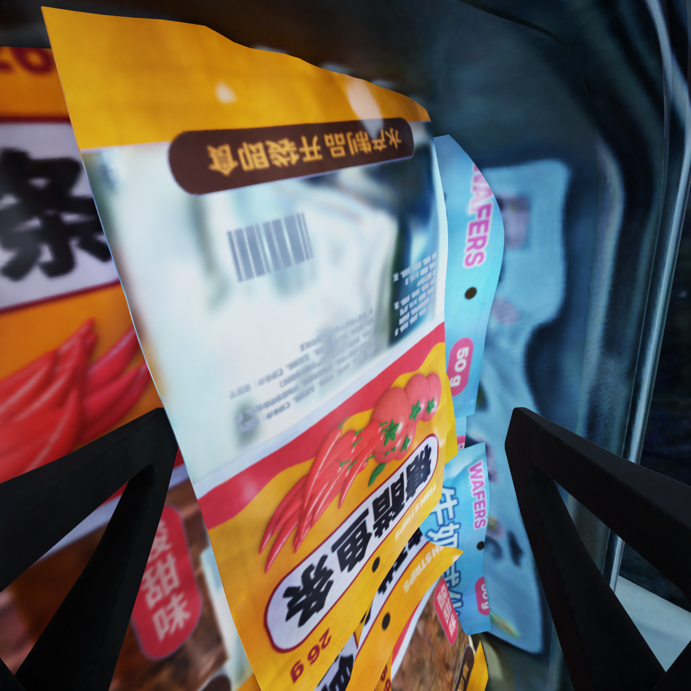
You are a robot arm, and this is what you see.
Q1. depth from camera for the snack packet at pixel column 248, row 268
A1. 11.4 cm

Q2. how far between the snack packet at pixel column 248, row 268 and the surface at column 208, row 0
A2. 5.5 cm

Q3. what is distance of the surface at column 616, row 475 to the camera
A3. 7.5 cm

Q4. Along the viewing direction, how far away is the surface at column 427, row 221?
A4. 17.0 cm

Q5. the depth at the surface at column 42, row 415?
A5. 10.0 cm

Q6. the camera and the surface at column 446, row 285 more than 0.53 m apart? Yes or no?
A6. no

